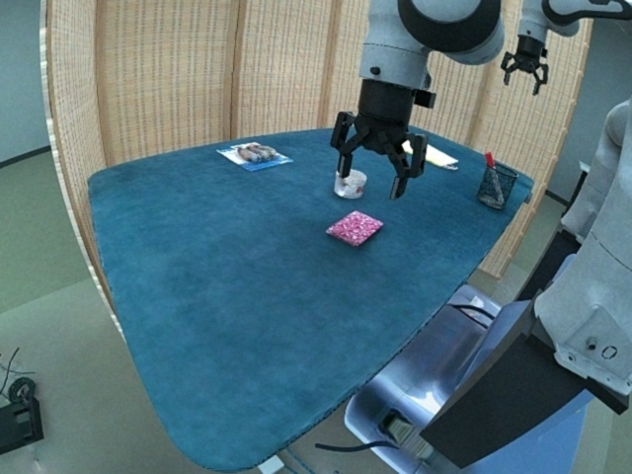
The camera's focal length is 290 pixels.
How far from the camera would you say the black mesh pen cup located at [486, 201] is (millimeters)? Answer in JSON. Answer: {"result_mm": 645}
What is the depth value of pixel [440, 166] (millimeters)? Answer in JSON. Answer: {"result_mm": 842}
Distance from camera to the pink playing card located at [351, 226] minus distance to pixel [589, 310]: what is it (millimeters)? Answer in JSON. Answer: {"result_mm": 230}
Estimate depth: pixel [611, 315]. In millimeters, please. Answer in JSON. Answer: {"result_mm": 216}
Please tell me the depth of pixel [586, 338] as seen from the camera. In millimeters, please. Answer in JSON. Answer: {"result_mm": 246}
Tell me how far into the scene pixel [542, 362] sits, measured from the camera. In millimeters, please. Answer in JSON. Answer: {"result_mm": 298}
